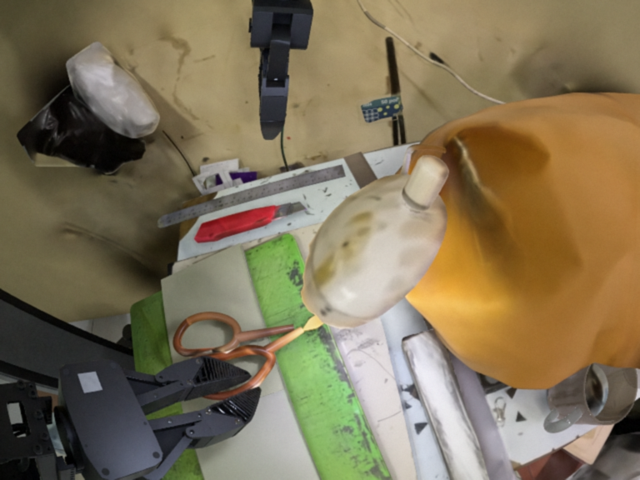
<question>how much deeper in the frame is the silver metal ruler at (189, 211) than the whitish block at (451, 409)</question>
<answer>250 mm</answer>
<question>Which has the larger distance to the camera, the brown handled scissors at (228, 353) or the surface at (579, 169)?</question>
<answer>The brown handled scissors at (228, 353)</answer>
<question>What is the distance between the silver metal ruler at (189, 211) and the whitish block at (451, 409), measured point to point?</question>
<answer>466 mm</answer>
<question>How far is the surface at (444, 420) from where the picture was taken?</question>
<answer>243 mm</answer>
